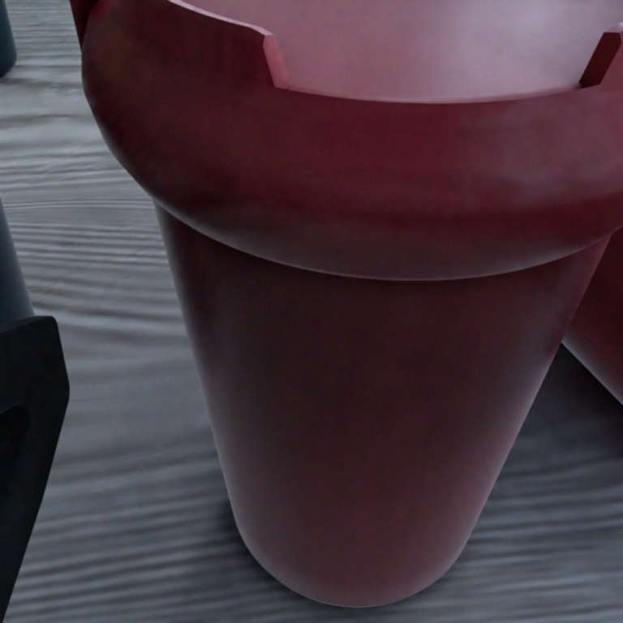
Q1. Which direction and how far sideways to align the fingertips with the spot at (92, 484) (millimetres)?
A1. left: 66 millimetres

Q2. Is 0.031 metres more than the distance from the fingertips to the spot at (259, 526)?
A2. no

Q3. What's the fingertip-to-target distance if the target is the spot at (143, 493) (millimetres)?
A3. approximately 107 millimetres

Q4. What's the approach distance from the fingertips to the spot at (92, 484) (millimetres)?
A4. approximately 55 millimetres

